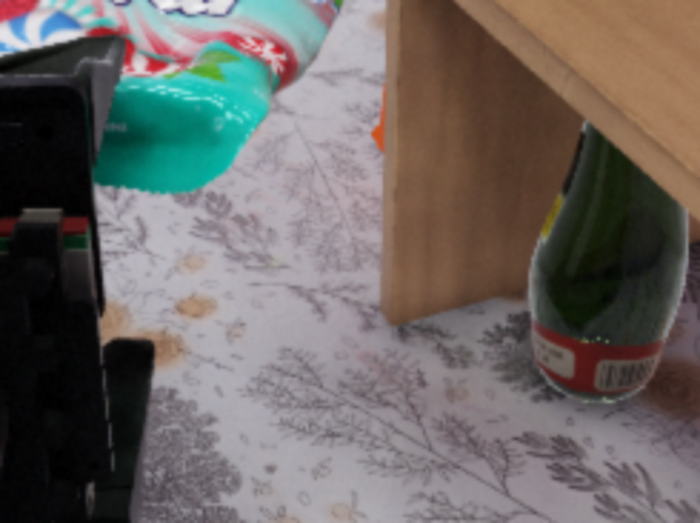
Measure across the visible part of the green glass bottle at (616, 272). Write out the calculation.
True size ≈ 6.8 cm
Edge pixels: (537, 244), (682, 296)
Apparent size = √((682 − 537)² + (296 − 244)²) = 154 px
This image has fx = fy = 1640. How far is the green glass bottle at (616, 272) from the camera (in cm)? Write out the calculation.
Depth = focal length × true size / apparent size = 1640 × 6.8 / 154 = 72.4 cm
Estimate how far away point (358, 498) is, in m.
0.726
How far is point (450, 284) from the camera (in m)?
0.814
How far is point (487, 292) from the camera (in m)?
0.826
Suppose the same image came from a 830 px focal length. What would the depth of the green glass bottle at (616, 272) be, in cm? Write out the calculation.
Depth = focal length × true size / apparent size = 830 × 6.8 / 154 = 36.6 cm
